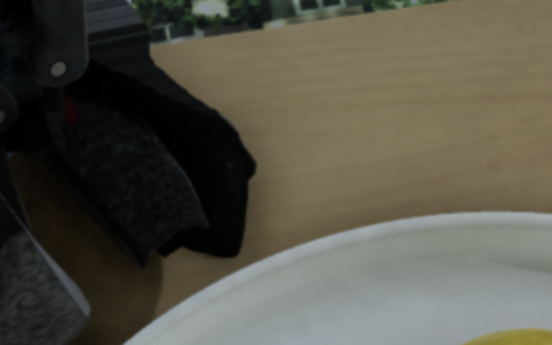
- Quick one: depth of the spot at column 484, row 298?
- 483 millimeters.
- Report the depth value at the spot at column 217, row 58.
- 537 millimeters.
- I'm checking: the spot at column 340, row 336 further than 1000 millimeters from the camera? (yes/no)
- No.
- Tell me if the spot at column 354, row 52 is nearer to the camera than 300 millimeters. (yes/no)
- No.
